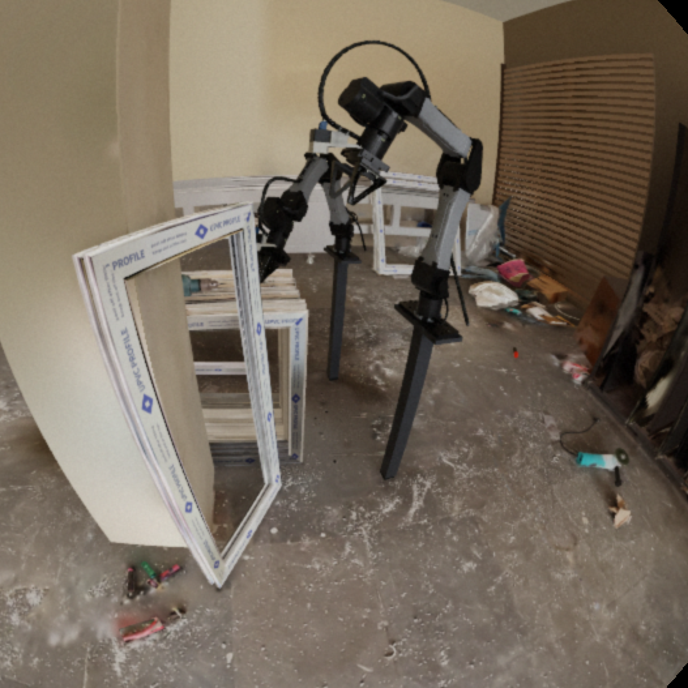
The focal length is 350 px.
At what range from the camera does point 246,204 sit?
663 mm

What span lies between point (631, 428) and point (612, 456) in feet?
1.16

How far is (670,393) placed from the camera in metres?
1.21

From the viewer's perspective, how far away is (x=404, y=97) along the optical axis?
520mm

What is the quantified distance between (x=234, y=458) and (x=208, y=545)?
469mm

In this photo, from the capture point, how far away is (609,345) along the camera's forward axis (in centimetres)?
159.0

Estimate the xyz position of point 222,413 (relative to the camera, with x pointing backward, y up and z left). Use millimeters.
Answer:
(-1349, -285, 492)

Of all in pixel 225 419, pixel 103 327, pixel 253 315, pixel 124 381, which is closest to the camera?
pixel 103 327

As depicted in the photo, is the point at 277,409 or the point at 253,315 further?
the point at 277,409

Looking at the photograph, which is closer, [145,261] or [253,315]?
[145,261]

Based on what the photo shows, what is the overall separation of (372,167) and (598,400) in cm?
190.1

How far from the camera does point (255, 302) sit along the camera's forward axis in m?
0.77

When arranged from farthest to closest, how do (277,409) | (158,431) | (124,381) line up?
(277,409) > (158,431) > (124,381)

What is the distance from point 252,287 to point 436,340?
0.44 m

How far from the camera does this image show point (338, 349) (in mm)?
1598

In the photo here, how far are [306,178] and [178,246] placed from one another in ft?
2.02

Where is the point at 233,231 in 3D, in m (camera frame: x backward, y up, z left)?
(-0.634, 0.221, 0.211)

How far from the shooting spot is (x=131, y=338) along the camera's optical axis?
1.376ft

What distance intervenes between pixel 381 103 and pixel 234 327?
0.65 metres

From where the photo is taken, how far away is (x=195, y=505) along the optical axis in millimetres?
617

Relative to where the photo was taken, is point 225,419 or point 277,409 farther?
point 277,409

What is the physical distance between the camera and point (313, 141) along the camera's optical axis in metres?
0.54

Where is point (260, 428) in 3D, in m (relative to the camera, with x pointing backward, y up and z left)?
(-0.942, -0.239, 0.231)
